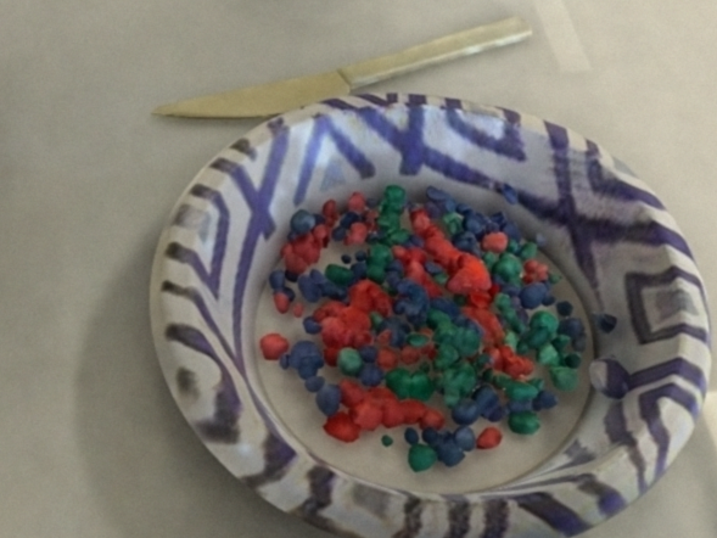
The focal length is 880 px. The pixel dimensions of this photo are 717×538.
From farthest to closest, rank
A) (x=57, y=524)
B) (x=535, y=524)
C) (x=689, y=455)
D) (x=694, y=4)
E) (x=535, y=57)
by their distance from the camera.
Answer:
(x=694, y=4) > (x=535, y=57) > (x=689, y=455) > (x=57, y=524) > (x=535, y=524)

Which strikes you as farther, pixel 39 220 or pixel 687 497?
pixel 39 220

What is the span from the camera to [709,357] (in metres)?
0.23

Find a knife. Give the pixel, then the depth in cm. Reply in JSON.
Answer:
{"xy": [298, 96], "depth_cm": 31.2}

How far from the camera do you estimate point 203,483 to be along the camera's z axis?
0.768ft

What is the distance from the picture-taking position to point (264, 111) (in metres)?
0.31

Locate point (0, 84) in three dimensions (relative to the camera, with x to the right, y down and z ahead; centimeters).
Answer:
(-11.7, -6.1, 30.5)

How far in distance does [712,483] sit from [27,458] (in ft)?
0.60

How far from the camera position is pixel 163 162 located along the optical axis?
29.3cm

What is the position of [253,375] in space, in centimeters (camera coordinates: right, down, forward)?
(-2.8, 2.9, 24.6)

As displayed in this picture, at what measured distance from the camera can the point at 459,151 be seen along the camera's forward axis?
282 mm

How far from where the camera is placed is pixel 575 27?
0.35 metres

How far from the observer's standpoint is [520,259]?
0.925 feet

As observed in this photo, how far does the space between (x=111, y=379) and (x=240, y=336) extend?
3.6cm

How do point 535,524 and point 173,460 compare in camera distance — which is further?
point 173,460

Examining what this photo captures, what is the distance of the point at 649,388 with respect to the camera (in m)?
0.23

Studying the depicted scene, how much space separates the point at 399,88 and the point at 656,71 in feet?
0.35

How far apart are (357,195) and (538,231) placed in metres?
0.06
